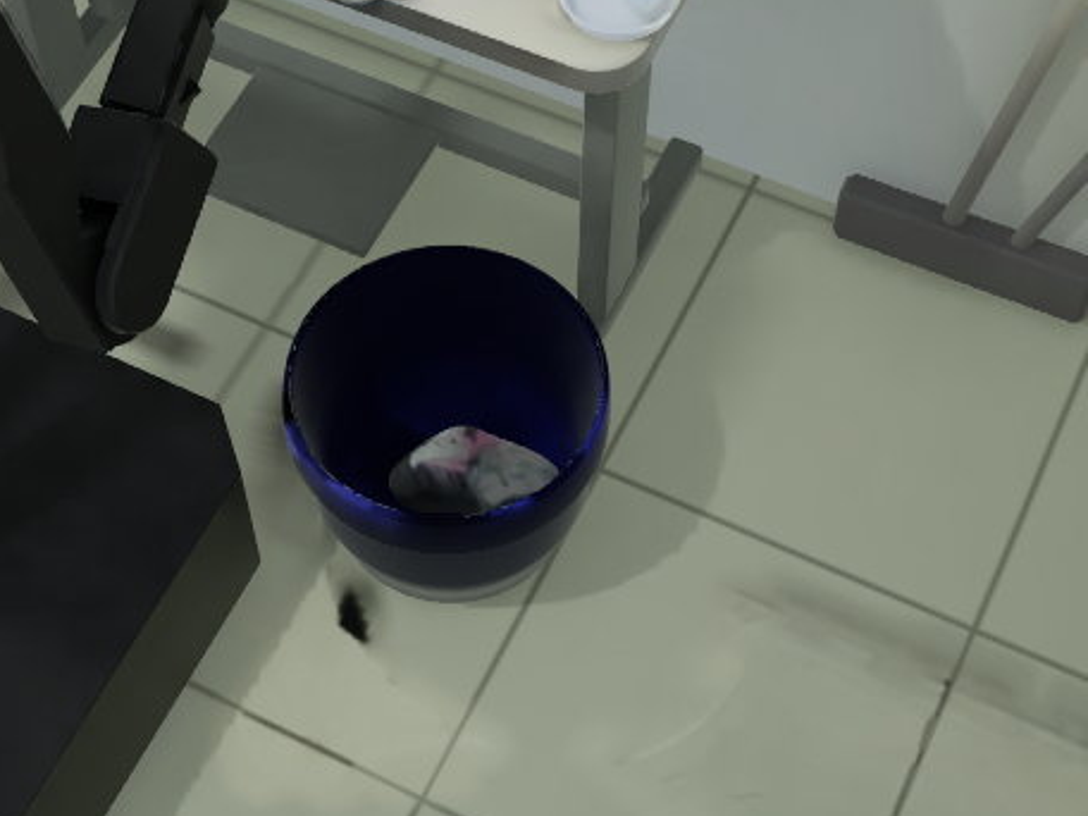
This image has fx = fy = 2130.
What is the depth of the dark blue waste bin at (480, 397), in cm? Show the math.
Physical span ~ 39.0 cm
Edges: (446, 246), (446, 603)
Apparent span = 603 - 246 = 357 px
Distance from the camera = focal length * physical span / apparent span = 2130 * 39.0 / 357 = 232.7 cm
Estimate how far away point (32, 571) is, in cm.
217.3
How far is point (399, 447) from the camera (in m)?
2.44
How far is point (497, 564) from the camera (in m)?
2.25
